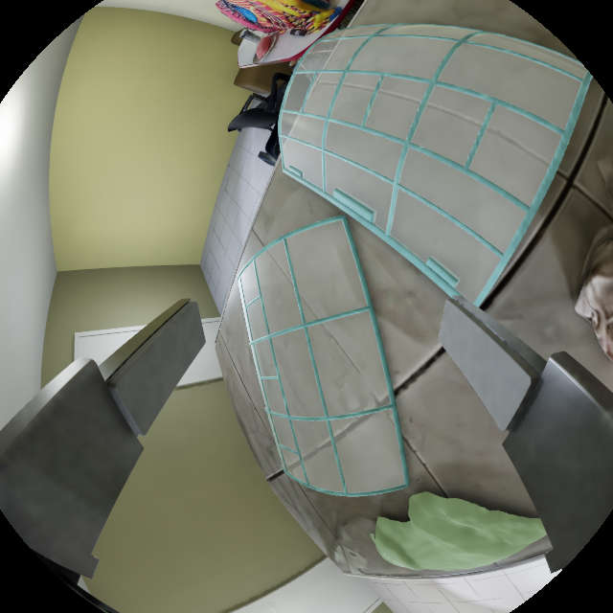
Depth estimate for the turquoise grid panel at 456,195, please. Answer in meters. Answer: ~0.133 metres
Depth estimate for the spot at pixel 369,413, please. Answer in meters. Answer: ~0.225 metres
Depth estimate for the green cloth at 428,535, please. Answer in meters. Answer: ~0.163 metres
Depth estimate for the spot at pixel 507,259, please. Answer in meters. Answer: ~0.118 metres
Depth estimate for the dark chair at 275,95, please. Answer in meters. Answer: ~1.363 metres
